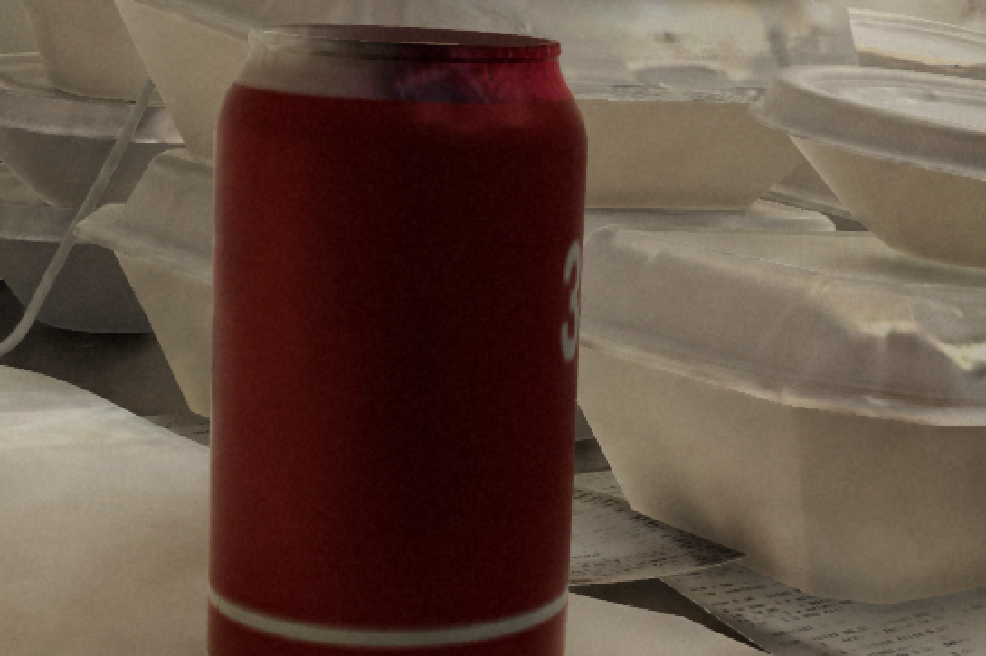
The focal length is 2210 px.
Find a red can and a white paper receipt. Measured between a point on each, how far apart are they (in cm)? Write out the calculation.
Red can: at (436, 459), depth ≈ 37.5 cm
White paper receipt: at (963, 631), depth ≈ 49.3 cm
Difference in the image plane ≈ 11.2 cm
Depth difference = 49.3 - 37.5 = 11.8 cm
Distance = sqrt(difference in the image plane^2 + depth difference^2) = sqrt(11.2^2 + 11.8^2) = 16.3 cm
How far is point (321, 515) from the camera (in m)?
0.375
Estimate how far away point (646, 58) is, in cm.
62.3
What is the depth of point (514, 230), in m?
0.375
